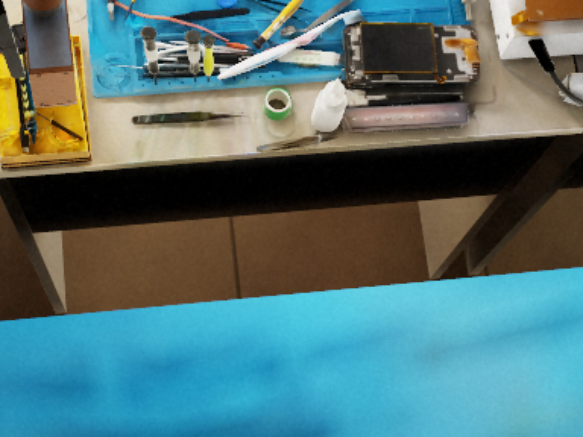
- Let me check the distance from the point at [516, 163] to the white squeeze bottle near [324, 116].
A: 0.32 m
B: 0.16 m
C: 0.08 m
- A
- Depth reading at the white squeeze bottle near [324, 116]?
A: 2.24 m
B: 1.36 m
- B
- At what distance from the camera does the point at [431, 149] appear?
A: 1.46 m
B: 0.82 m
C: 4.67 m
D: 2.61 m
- A
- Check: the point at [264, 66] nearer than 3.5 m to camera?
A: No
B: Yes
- B
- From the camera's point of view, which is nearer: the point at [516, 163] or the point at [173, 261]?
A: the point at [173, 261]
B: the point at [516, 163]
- B
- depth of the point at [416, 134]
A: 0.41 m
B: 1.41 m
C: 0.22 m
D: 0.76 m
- B
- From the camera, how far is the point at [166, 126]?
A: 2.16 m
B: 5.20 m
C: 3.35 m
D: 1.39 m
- D
